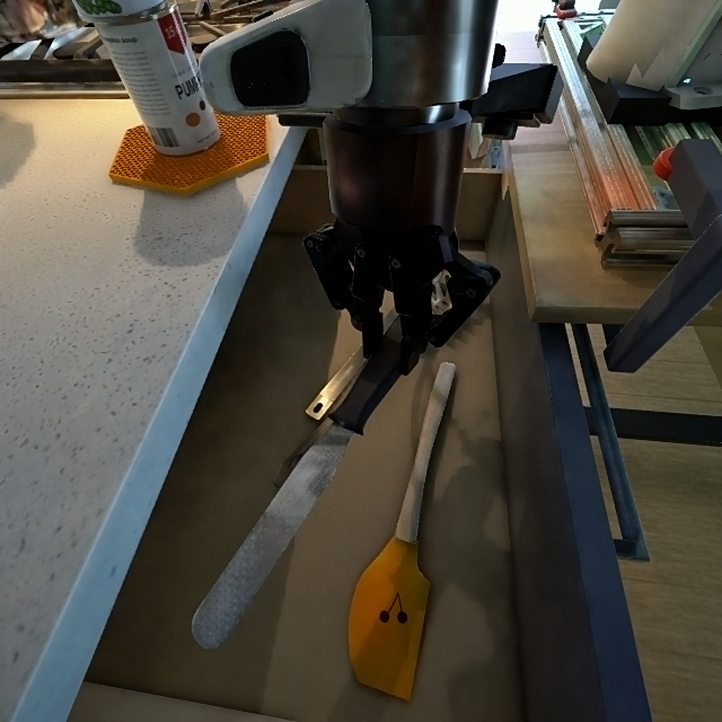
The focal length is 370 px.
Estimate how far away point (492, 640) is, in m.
0.316
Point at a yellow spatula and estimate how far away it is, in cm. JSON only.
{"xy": [402, 592], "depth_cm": 33.1}
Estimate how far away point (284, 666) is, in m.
0.314
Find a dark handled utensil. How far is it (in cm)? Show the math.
Position in the image: (319, 456)
Edges: (290, 473), (321, 494)
Apparent size = sqrt((321 - 290)^2 + (494 - 473)^2) = 37 px
True size: about 2.7 cm
Distance = focal length * true size / apparent size = 370 * 2.7 / 37 = 27.0 cm
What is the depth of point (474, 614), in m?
0.327
